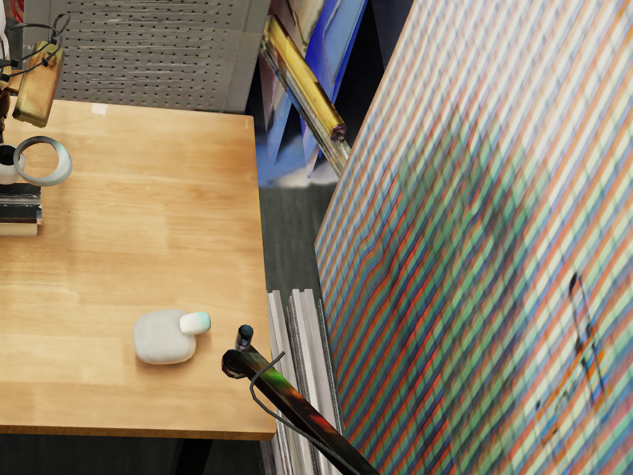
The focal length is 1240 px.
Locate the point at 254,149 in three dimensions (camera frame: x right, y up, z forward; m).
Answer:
(-0.103, 0.146, 2.045)

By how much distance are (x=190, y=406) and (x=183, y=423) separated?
2.8 centimetres

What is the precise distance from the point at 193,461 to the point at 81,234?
0.386m

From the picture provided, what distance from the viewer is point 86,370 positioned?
172.6 cm

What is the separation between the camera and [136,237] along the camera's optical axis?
188.4 cm

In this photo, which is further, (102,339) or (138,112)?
(138,112)

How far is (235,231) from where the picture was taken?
1.932 m

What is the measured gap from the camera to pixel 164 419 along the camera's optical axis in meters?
1.705

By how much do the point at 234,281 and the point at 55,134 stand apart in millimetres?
386

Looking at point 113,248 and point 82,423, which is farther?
point 113,248

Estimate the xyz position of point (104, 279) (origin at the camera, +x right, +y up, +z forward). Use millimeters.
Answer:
(-313, -62, 1824)

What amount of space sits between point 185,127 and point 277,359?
0.772m

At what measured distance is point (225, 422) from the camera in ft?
5.650

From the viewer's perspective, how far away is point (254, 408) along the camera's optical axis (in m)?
1.746

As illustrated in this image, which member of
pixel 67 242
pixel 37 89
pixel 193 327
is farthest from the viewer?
pixel 67 242

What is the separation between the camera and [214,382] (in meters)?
1.758

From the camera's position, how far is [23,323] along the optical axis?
1.750 metres

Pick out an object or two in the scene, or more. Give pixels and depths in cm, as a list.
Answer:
- controller (13, 165): 173.0 cm
- light grey rounded gadget (180, 329): 171.6 cm
